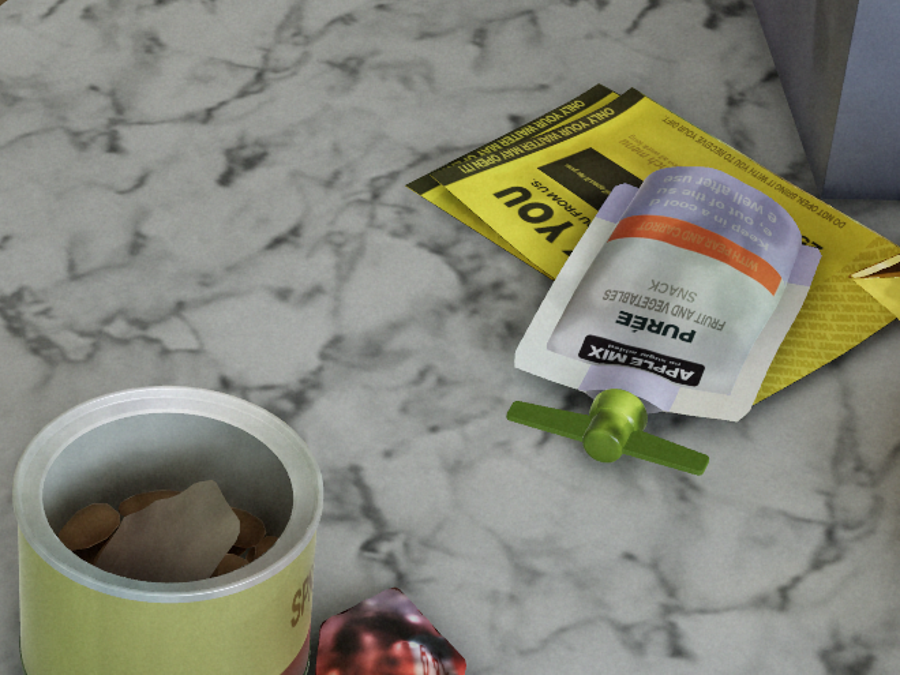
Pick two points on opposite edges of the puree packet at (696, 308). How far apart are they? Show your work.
True span: about 7.9 cm
Edges: (575, 247), (777, 349)
Apparent span = sqrt((777 - 575)^2 + (349 - 247)^2) = 226 px
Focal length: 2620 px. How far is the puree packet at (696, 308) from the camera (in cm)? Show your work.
Distance from the camera = focal length * true span / apparent span = 2620 * 7.9 / 226 = 91.6 cm
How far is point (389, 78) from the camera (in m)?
1.003
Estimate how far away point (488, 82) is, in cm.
100.2
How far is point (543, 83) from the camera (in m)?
1.002
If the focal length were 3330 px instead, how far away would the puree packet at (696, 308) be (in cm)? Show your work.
Distance from the camera = focal length * true span / apparent span = 3330 * 7.9 / 226 = 116.4 cm
